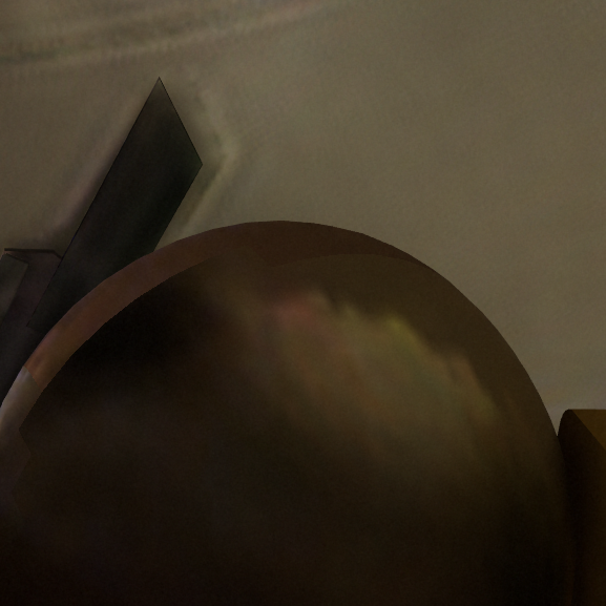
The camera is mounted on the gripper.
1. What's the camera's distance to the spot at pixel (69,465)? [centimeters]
The camera is 7.1cm from the spot at pixel (69,465).
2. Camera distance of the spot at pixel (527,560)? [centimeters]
Approximately 7.8cm.
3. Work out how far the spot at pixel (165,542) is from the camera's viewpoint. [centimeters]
6.8cm, roughly.
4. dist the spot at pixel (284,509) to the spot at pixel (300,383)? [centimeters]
Close to 1.0cm.
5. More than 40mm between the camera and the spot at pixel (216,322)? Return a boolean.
True
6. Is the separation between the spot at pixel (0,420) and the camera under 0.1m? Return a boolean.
True
